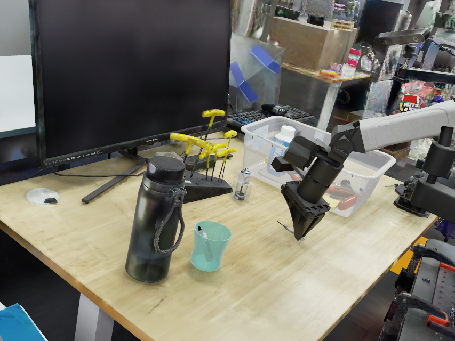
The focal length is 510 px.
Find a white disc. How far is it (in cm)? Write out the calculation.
Location: (49, 198)
Edges: (24, 195), (58, 195)
Span in pixels = 58 − 24 = 34 px
True span ≈ 7.7 cm
Depth = focal length × true span / span in pixels = 510 × 7.7 / 34 = 115.5 cm
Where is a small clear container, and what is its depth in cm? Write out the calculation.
Location: (244, 181)
Edges: (238, 201), (246, 167)
Span in pixels = √((246 − 238)² + (201 − 167)²) = 35 px
True span ≈ 9.3 cm
Depth = focal length × true span / span in pixels = 510 × 9.3 / 35 = 135.5 cm
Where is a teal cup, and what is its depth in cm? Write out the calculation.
Location: (204, 256)
Edges: (200, 269), (216, 222)
Span in pixels = √((216 − 200)² + (269 − 222)²) = 50 px
True span ≈ 10.3 cm
Depth = focal length × true span / span in pixels = 510 × 10.3 / 50 = 105.1 cm
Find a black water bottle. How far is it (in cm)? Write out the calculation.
Location: (156, 248)
Edges: (132, 224), (183, 233)
Span in pixels = √((183 − 132)² + (233 − 224)²) = 52 px
True span ≈ 9.3 cm
Depth = focal length × true span / span in pixels = 510 × 9.3 / 52 = 91.2 cm
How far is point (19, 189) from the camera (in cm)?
118.9
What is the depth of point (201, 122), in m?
1.571
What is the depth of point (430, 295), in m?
1.139
